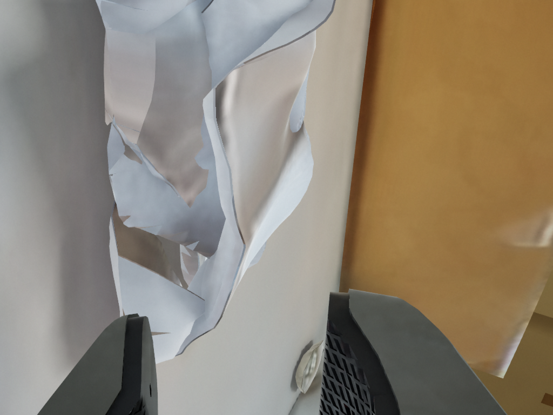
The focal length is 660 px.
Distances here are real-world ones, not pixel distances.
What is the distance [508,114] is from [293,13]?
205 millimetres

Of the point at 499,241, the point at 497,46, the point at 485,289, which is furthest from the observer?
the point at 485,289

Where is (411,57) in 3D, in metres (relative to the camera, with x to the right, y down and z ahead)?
(0.061, -0.068, 0.300)

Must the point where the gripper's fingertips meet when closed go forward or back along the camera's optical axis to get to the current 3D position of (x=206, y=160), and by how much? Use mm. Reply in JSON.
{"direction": "forward", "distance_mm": 26}

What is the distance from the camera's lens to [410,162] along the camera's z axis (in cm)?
33.3

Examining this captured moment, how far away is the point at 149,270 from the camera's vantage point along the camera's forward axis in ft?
0.428

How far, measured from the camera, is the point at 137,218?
0.128 metres

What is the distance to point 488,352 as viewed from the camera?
1.320 ft

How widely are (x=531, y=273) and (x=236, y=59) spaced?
270 millimetres

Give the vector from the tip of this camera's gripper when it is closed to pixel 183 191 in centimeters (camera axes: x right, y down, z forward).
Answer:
(-1.2, -2.2, 2.3)

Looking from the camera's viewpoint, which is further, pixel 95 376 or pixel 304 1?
pixel 304 1

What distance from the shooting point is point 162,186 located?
0.128m

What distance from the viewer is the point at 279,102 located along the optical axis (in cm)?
11.2

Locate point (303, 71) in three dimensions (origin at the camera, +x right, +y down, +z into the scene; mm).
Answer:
(5, -24, 115)

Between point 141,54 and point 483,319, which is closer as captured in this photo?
point 141,54

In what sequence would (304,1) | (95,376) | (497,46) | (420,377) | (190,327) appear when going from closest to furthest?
(420,377) → (95,376) → (304,1) → (190,327) → (497,46)

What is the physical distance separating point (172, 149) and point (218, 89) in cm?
3.0

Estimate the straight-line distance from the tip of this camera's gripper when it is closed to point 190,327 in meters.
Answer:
0.034

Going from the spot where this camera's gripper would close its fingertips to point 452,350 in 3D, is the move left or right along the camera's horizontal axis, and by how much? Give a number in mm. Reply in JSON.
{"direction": "right", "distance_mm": 25}

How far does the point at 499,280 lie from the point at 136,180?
27.4 cm

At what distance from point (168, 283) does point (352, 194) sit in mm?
240

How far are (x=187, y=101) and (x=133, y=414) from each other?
0.175 feet

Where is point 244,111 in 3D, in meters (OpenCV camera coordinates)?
(-0.005, -0.015, 0.102)

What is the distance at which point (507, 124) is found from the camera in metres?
0.295

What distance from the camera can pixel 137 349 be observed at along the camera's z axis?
3.69 inches

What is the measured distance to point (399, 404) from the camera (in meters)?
0.067

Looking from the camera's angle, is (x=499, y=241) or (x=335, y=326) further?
(x=499, y=241)
